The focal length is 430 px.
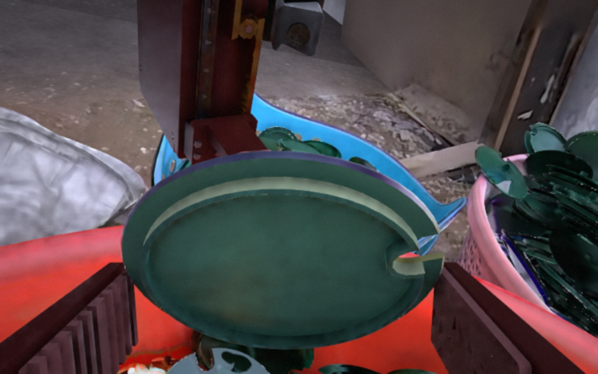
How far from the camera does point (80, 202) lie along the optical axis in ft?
2.808

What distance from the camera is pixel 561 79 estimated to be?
3.799ft

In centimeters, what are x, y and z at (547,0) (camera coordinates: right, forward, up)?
(60.1, 103.9, 45.1)

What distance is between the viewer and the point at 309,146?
0.678 meters

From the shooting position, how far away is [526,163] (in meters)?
0.563

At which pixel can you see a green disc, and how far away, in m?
[250, 236], 0.097 m

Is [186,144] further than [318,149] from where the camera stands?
No

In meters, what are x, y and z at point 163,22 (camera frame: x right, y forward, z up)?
(-0.071, 0.226, 0.086)

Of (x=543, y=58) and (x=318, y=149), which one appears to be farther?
(x=543, y=58)

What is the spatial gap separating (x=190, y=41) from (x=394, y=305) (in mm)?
160

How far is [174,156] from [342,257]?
0.563m

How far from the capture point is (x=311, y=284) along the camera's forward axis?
111 millimetres

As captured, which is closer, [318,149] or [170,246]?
[170,246]

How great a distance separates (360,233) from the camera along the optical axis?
3.73 inches

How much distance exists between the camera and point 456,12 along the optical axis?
132.4 centimetres

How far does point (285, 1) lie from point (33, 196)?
2.421 ft

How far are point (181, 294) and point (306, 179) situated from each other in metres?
0.053

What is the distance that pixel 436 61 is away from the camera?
56.89 inches
